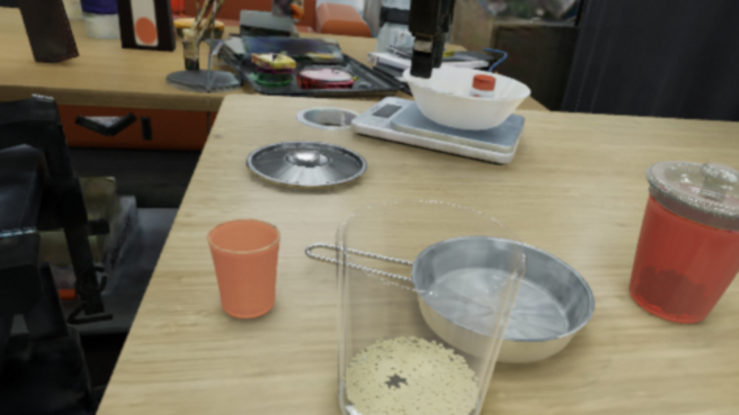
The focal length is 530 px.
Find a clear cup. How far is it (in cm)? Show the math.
Position in the image: (436, 369)
Edge pixels: (337, 326), (507, 326)
Span in pixels = 507 - 337 = 170 px
Physical span ≈ 7.6 cm
Depth = focal length · physical span / span in pixels = 530 · 7.6 / 170 = 23.7 cm
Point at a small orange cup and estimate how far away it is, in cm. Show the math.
Position in the image: (232, 245)
Edge pixels: (243, 218), (243, 317)
Span in pixels = 317 - 218 = 99 px
Physical span ≈ 6.2 cm
Depth = focal length · physical span / span in pixels = 530 · 6.2 / 99 = 33.2 cm
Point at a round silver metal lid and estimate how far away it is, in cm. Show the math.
Position in the image: (296, 170)
Edge pixels: (246, 164), (366, 164)
Span in pixels = 366 - 246 = 120 px
Physical span ≈ 11.9 cm
Depth = focal length · physical span / span in pixels = 530 · 11.9 / 120 = 52.6 cm
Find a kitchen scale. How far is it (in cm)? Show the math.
Position in the image: (478, 144)
Edge pixels: (353, 117), (518, 141)
Span in pixels = √((518 - 353)² + (141 - 117)²) = 167 px
Physical span ≈ 20.3 cm
Depth = focal length · physical span / span in pixels = 530 · 20.3 / 167 = 64.4 cm
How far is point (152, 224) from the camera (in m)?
1.702
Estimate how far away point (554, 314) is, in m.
0.369
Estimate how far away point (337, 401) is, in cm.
28.0
